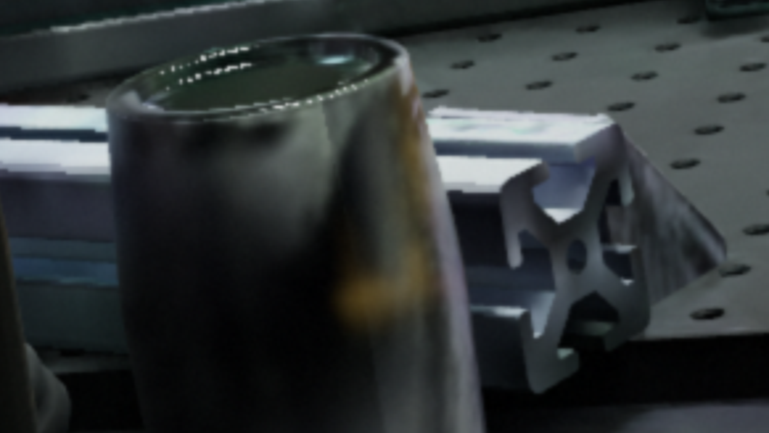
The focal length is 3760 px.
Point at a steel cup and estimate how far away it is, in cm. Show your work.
Position in the image: (286, 423)
Opposite edges: (127, 338), (467, 281)
Apparent size = sqrt((467 - 127)^2 + (338 - 281)^2) = 345 px
Real size: about 5.9 cm
Depth = focal length * real size / apparent size = 3760 * 5.9 / 345 = 64.3 cm
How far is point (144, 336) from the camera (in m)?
0.638
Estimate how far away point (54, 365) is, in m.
0.739
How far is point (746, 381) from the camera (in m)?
0.685
